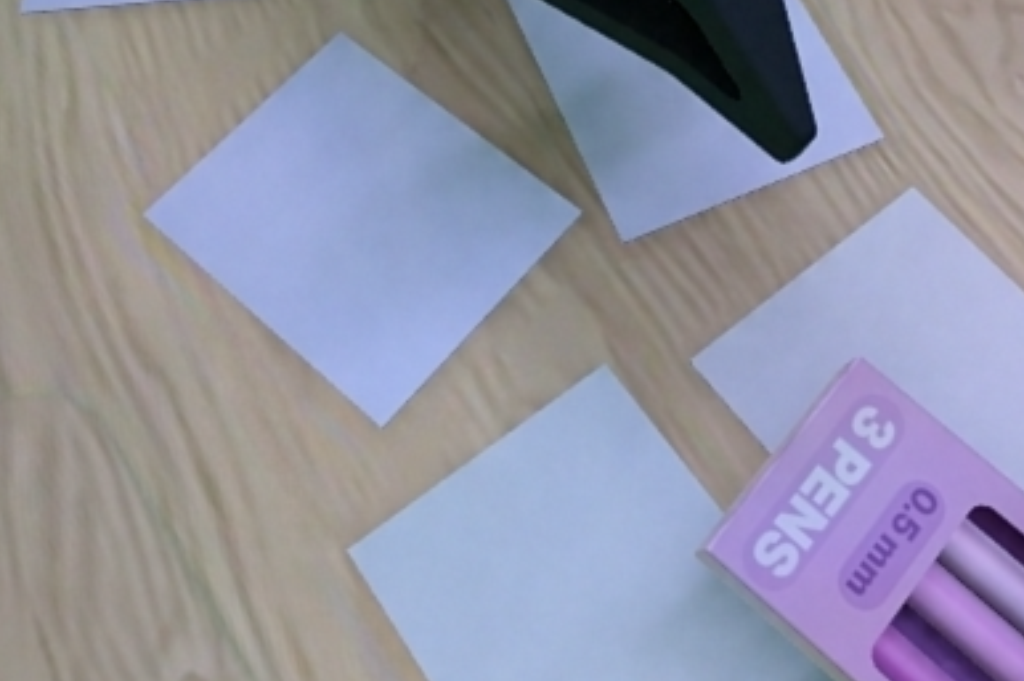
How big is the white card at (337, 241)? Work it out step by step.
Real span ≈ 8.9 cm
Endpoints: (265, 323), (452, 114)
Apparent span = √((452 − 265)² + (323 − 114)²) = 280 px
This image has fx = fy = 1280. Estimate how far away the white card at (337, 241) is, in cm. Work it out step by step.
Depth = focal length × real span ÷ apparent span = 1280 × 8.9 ÷ 280 = 40.7 cm
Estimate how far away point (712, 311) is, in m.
0.381
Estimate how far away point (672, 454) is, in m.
0.360
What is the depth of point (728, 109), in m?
0.257
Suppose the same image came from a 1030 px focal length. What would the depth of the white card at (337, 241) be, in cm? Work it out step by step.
Depth = focal length × real span ÷ apparent span = 1030 × 8.9 ÷ 280 = 32.7 cm
